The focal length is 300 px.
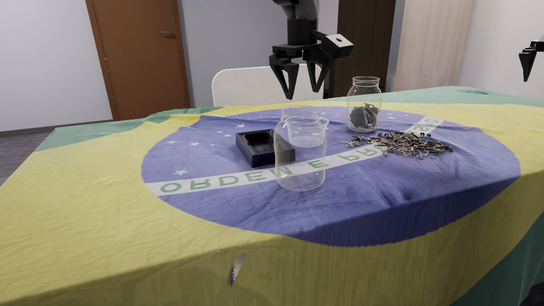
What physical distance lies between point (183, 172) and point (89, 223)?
0.738 ft

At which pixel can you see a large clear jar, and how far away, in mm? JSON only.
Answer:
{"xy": [364, 110], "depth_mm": 897}

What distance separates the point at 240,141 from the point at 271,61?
283 mm

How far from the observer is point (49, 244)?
477 millimetres

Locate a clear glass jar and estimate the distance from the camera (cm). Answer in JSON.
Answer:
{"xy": [292, 130], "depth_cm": 55.9}

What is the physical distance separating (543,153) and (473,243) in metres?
0.32

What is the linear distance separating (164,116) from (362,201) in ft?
2.60

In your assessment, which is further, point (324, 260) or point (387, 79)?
point (387, 79)

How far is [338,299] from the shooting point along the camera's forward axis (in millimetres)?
575

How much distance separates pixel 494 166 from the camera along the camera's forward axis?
697 millimetres

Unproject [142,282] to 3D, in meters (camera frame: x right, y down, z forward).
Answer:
(-0.185, 0.185, 0.430)

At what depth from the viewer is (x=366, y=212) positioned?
537 mm

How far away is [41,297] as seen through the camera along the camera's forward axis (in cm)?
38.9

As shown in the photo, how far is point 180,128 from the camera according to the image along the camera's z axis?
100.0cm

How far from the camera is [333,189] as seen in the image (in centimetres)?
61.6

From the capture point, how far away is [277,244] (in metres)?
0.49

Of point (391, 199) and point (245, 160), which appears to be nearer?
point (391, 199)

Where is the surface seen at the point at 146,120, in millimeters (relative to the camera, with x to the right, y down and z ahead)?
(-458, -119, 1100)

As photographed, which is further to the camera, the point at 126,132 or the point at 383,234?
the point at 126,132
